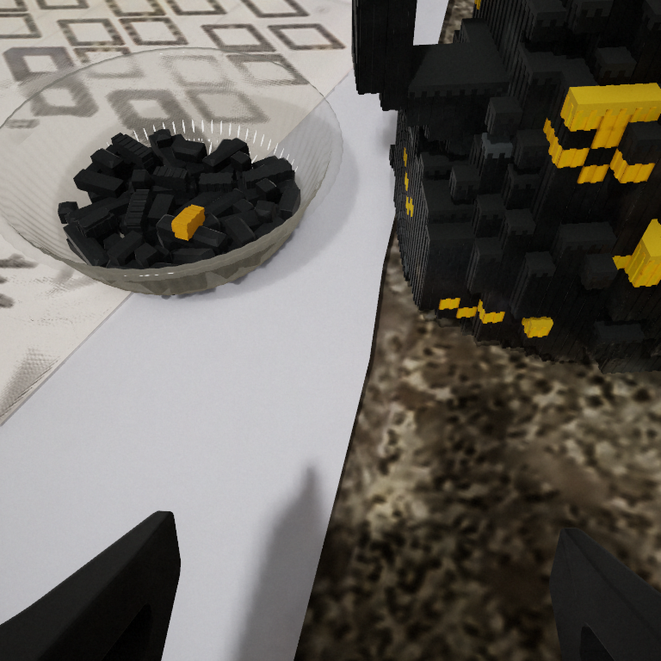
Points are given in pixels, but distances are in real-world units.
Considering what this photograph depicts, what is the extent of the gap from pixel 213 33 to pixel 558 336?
11.75 inches

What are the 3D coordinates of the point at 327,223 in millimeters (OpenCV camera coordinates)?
(-1, -49, 278)

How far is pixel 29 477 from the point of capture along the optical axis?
0.21 metres

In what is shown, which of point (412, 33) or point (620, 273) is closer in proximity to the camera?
point (412, 33)

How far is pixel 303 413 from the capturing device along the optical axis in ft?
0.73

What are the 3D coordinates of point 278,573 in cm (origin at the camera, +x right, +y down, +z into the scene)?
(-1.6, 7.6, 19.0)

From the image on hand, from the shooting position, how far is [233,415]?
0.740 ft

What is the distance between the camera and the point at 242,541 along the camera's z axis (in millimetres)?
197

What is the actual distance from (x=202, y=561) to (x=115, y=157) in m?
0.18

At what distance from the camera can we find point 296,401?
0.743 ft

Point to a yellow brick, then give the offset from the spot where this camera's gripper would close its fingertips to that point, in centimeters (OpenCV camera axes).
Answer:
(181, 223), offset (-6.4, -8.0, 13.2)

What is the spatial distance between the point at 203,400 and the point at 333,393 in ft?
0.16

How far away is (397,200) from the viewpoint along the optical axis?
26.0 centimetres

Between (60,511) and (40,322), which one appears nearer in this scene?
(60,511)

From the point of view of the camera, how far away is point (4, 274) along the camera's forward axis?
0.27 metres

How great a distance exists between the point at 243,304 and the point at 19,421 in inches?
3.78

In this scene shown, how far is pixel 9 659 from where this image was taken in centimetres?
6.3

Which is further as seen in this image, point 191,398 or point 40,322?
point 40,322

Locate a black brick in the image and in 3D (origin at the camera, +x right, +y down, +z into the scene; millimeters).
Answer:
[83,182], at (-110, -66, 269)
